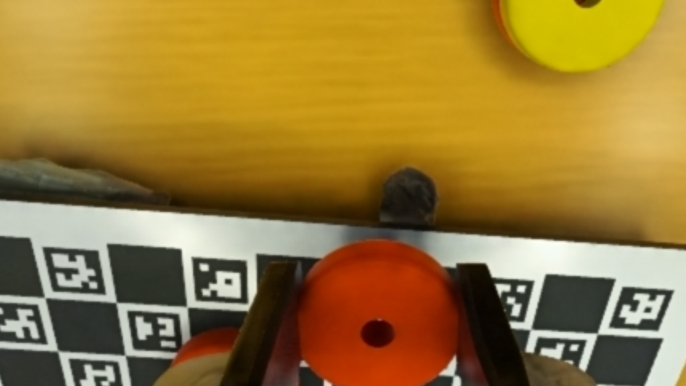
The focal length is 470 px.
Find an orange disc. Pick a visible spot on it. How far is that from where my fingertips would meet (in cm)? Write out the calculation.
Where the fingertips would meet: pixel (378, 297), depth ~ 11.1 cm
Orange disc: pixel (417, 308), depth ~ 10.1 cm
Ahead = object depth - fingertip depth = 10.1 - 11.1 = -1.0 cm
Right of the fingertips ~ 0.8 cm
Down from the fingertips ~ 0.0 cm
Total distance = sqrt(ahead**2 + right**2 + down**2) = sqrt((-1.0)**2 + 0.8**2 + 0.0**2) = 1.3 cm
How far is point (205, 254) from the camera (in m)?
0.129
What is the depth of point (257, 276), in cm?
13.2
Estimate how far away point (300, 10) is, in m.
0.129
